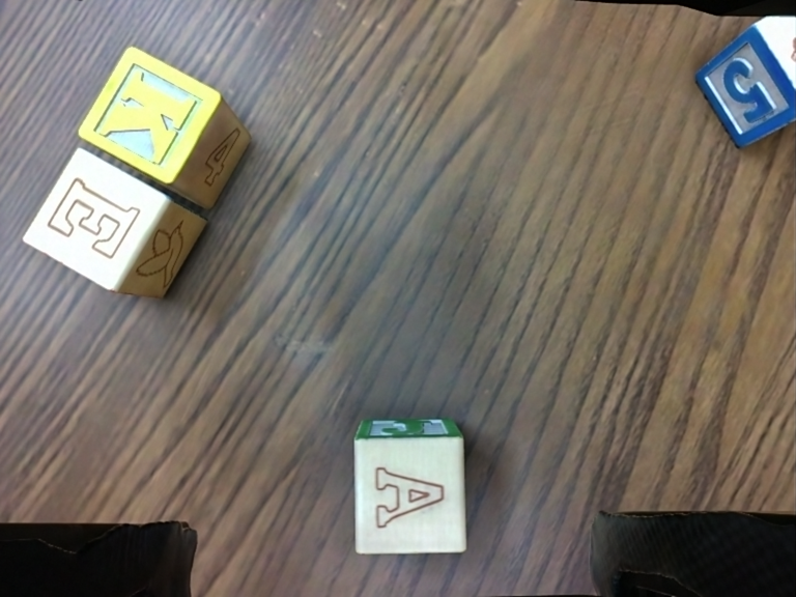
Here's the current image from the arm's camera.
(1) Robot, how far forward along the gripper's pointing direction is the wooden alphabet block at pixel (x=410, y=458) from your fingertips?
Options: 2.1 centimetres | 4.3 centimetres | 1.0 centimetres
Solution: 4.3 centimetres
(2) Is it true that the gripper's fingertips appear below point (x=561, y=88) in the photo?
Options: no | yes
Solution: yes
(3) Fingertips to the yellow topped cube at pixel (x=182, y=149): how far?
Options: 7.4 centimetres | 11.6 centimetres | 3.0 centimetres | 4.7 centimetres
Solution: 11.6 centimetres
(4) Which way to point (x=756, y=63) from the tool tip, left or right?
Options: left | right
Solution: right
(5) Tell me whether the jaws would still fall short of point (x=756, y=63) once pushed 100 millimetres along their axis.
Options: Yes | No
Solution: No
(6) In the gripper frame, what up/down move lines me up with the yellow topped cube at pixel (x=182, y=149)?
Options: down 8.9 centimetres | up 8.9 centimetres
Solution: up 8.9 centimetres
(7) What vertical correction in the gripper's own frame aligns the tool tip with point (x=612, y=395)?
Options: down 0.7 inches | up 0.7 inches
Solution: up 0.7 inches
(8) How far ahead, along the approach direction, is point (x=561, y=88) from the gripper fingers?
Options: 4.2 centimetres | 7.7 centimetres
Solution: 7.7 centimetres
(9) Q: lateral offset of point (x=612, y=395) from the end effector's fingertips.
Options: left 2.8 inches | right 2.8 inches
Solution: right 2.8 inches
